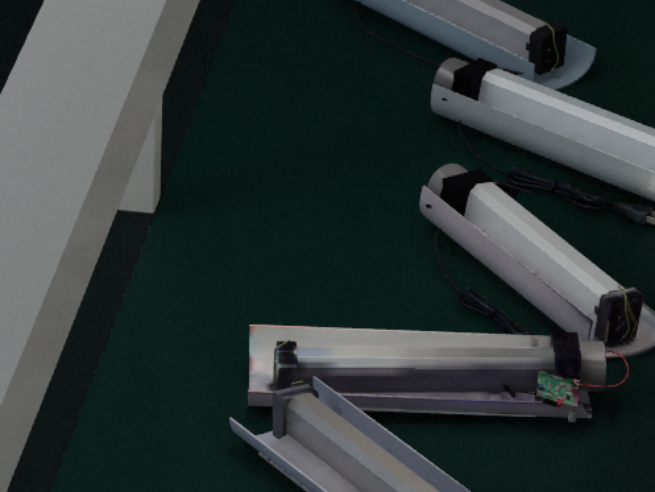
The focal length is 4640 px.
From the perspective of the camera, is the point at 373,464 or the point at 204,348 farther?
the point at 204,348

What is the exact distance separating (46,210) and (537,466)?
1691 mm

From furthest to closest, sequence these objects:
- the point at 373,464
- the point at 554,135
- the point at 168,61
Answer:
the point at 554,135 → the point at 373,464 → the point at 168,61

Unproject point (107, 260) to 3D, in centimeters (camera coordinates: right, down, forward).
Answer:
(-22.8, 1.5, 482.2)

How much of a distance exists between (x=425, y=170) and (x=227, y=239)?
275 mm

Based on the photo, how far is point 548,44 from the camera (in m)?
5.217

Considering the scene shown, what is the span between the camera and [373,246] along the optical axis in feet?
16.002

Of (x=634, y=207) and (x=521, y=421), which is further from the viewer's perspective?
(x=634, y=207)

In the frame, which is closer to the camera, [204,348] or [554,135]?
[204,348]

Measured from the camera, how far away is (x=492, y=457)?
449.7 centimetres

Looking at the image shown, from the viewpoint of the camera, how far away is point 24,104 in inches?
117.37

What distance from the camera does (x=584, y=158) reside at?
500.1 centimetres

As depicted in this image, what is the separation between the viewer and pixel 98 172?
2.910m

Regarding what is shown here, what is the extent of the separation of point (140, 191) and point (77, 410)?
0.426m

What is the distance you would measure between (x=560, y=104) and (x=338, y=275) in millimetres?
389

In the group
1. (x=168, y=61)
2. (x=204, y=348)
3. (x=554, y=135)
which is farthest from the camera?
(x=554, y=135)

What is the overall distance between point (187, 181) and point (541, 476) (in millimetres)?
699

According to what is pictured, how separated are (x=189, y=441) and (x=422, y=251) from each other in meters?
0.473

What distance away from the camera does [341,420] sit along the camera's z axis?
4.426m

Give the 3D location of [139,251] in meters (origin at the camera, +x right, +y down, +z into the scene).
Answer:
(-0.196, 0.005, 4.843)

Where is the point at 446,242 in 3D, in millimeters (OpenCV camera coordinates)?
(125, -4, 4892)

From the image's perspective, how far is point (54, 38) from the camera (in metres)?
3.071

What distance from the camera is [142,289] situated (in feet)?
15.660
